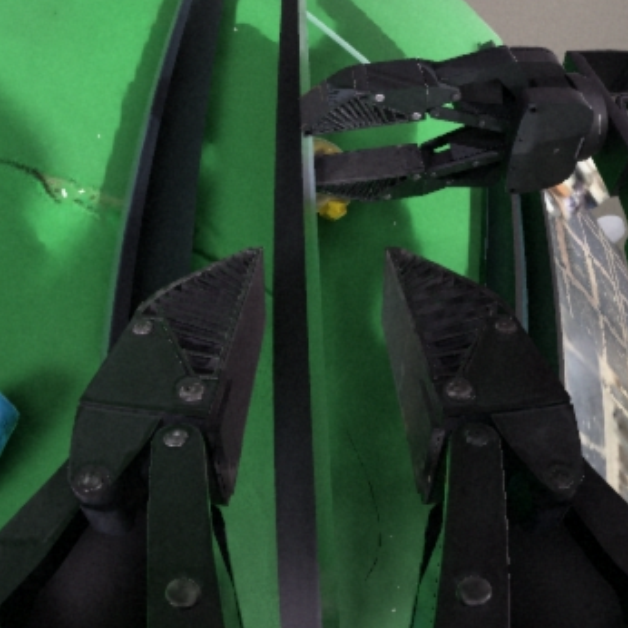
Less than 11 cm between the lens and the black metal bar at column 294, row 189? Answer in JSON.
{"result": false}
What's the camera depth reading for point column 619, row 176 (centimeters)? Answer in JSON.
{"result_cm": 20.7}
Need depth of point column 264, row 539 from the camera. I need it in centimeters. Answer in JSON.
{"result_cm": 22.9}
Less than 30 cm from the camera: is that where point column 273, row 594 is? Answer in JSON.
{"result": true}
